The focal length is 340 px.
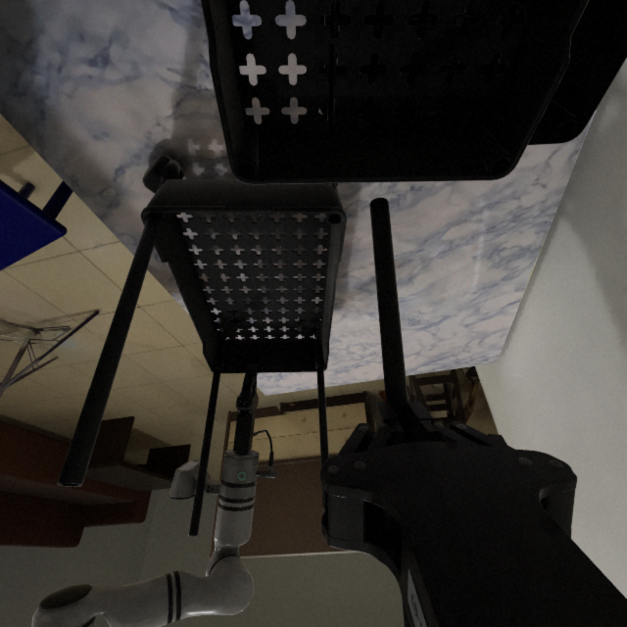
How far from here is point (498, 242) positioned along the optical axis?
1.731 ft

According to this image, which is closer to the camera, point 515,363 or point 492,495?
point 492,495

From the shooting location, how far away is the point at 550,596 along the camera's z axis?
0.075 meters

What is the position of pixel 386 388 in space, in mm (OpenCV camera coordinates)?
(40, 41, 189)

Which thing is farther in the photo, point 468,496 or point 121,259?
point 121,259

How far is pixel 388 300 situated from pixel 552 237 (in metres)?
0.477

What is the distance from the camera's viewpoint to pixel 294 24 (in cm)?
30.7

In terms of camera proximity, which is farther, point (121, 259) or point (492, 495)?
point (121, 259)

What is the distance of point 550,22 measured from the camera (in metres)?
0.198

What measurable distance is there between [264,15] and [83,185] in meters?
0.336

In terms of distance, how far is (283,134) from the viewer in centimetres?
26.8

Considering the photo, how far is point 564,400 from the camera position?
580 millimetres

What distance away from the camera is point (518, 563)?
8.3cm

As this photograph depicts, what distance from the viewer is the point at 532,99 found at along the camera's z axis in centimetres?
21.5

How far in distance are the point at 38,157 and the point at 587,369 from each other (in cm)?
155.3

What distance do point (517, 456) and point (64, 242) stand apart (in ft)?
5.649

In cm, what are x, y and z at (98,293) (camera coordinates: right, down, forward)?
(-104.7, -9.8, 166.9)
